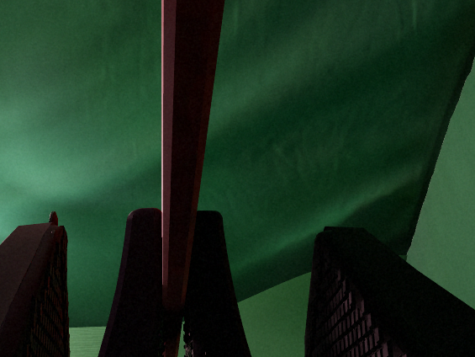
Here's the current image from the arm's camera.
Query: Is the surface at (110, 315) left or right of the robot hand?
Options: right | left
Result: left
Query: Hey, is the surface at (129, 319) within 3 centimeters of your fingertips right now?
Options: Yes | No
Result: No
Query: camera image wise should i go up or down to be aiming at the surface at (110, 315)
Options: down | up
Result: down
